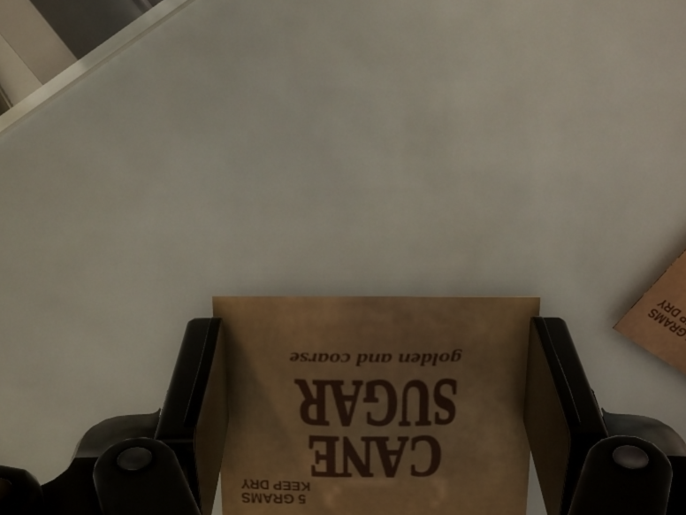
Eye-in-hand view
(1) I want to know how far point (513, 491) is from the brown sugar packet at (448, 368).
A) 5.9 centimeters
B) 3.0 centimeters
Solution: B
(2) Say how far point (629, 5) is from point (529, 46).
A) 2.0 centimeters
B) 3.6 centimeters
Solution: A
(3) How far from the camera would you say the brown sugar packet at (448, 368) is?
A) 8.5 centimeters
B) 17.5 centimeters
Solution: B
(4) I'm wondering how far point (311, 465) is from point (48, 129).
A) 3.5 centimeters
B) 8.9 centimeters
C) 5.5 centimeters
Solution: B
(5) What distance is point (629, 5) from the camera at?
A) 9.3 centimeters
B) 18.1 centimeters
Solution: B
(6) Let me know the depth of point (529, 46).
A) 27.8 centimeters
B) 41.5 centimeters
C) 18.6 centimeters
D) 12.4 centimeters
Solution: C
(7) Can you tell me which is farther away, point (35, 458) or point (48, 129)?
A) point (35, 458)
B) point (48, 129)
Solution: A
